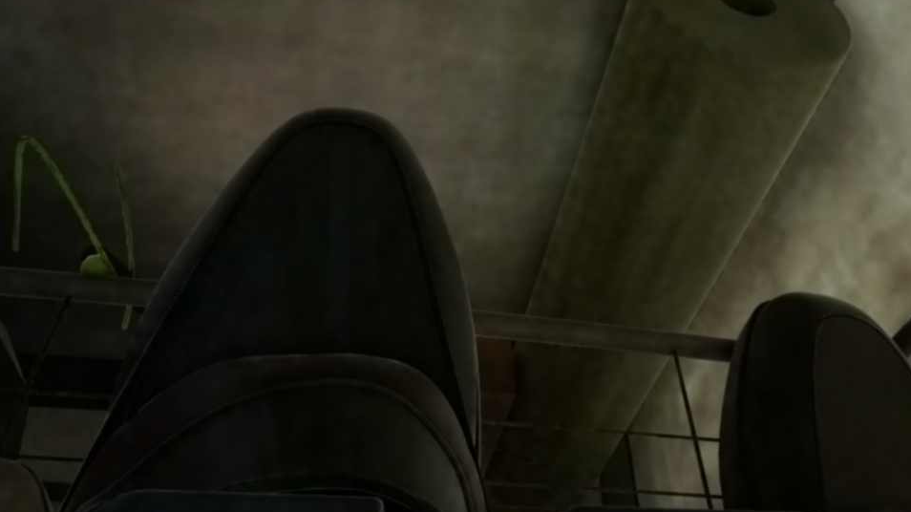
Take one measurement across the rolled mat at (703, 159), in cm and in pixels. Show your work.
Real size ≈ 13.3 cm
Endpoints: (588, 122), (772, 182)
Size in the image = √((772 - 588)² + (182 - 122)²) = 194 px
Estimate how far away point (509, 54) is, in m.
0.541
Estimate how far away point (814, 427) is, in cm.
29.0
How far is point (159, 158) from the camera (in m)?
0.596
